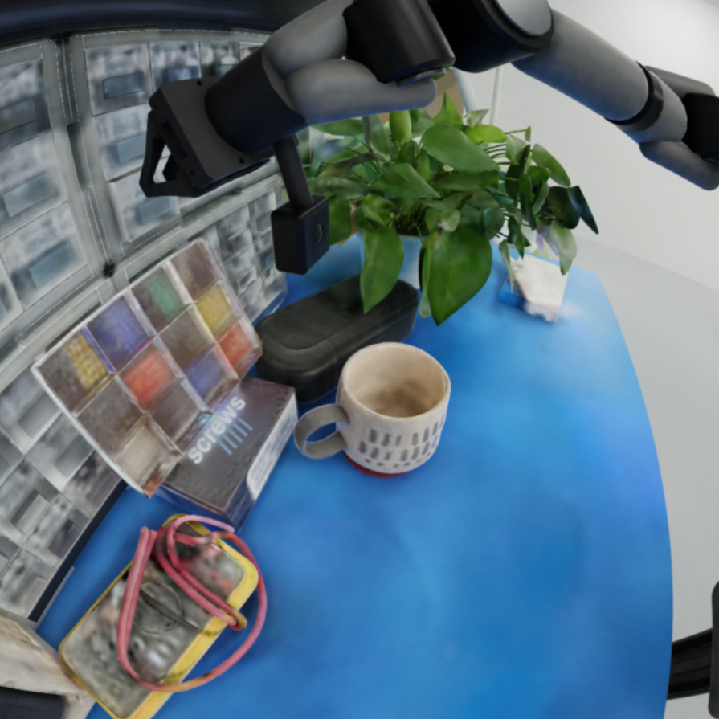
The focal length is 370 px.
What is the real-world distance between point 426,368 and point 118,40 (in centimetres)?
38.3

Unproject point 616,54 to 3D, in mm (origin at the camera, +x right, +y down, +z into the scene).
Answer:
(179, -207, 146)

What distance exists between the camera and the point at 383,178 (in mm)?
343

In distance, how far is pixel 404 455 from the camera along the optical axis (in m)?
0.306

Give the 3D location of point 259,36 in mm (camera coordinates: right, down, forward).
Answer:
(-106, -353, 283)

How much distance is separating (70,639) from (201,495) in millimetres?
168

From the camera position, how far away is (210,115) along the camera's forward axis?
16.0cm

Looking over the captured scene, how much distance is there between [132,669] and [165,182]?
1.106ft

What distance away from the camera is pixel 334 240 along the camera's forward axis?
0.401 metres

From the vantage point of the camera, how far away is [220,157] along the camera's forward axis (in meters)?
0.170

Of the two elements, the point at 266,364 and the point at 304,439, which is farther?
the point at 266,364

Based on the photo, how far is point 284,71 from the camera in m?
0.144

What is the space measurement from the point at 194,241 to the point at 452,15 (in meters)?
0.268

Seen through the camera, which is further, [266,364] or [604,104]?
[266,364]

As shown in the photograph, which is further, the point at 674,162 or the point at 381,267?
the point at 381,267

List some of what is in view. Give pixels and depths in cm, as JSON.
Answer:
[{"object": "beige mug", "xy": [388, 430], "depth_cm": 28.5}, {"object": "green potted plant", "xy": [444, 237], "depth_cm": 38.2}, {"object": "clear parts box", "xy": [101, 370], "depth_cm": 21.5}, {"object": "yellow multimeter", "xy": [161, 651], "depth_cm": 17.1}]

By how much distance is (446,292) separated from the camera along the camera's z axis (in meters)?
0.405

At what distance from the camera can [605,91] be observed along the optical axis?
0.549ft
